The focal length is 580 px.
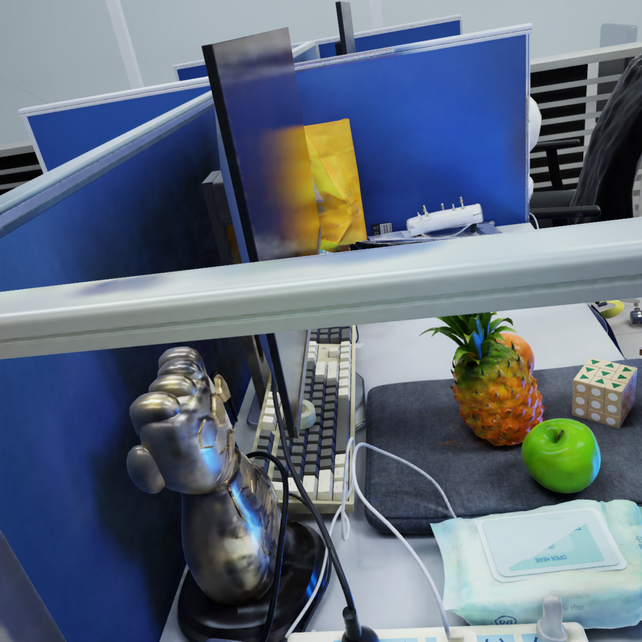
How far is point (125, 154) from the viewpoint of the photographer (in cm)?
62.9

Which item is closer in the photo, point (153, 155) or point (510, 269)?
point (510, 269)

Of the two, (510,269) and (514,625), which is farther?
(514,625)

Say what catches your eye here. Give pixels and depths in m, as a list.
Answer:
- white charger cable (445, 620): 0.424 m
- green apple (551, 455): 0.610 m
- puzzle cube (599, 398): 0.711 m

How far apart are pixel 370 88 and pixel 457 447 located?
0.913 metres

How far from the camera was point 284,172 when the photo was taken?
2.308ft

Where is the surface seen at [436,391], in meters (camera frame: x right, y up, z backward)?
(0.169, -0.103, -0.847)

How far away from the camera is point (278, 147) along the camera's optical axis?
68.1cm

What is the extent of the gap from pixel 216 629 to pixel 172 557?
0.108 meters

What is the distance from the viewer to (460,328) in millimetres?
687

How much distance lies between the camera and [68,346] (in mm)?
236

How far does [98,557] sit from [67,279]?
0.802ft

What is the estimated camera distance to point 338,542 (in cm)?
66.5

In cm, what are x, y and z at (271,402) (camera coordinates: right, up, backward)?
(-7.2, -11.7, -83.5)

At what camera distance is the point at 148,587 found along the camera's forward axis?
589 millimetres

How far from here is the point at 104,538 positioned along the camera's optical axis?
519mm

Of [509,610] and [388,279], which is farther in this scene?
[509,610]

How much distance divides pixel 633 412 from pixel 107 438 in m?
0.625
